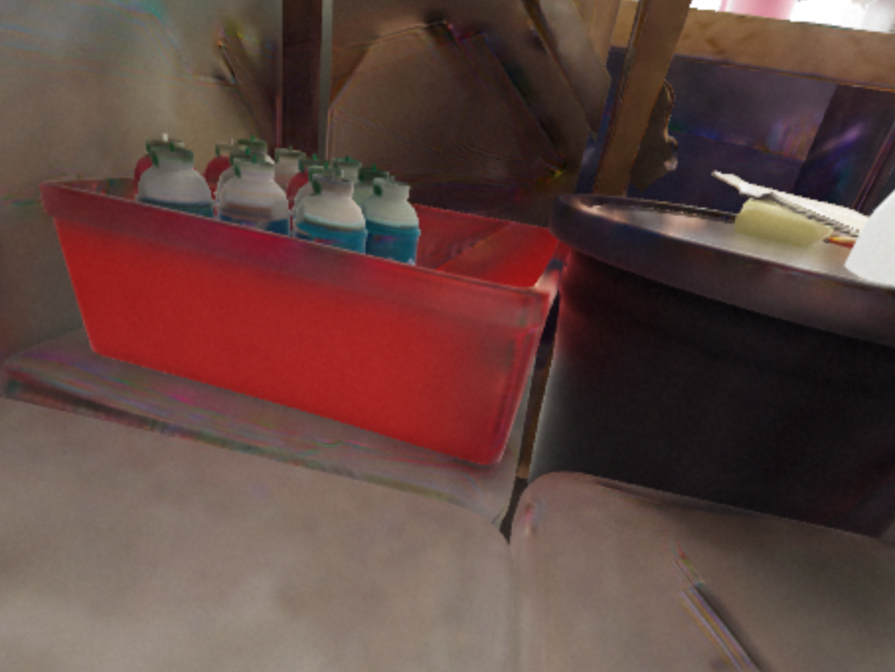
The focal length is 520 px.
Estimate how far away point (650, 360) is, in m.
0.47
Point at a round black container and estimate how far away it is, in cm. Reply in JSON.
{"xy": [724, 257], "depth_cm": 39.1}
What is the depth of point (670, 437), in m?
0.49
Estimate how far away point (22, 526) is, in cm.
31.7
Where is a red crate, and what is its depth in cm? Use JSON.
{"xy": [481, 329], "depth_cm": 38.2}
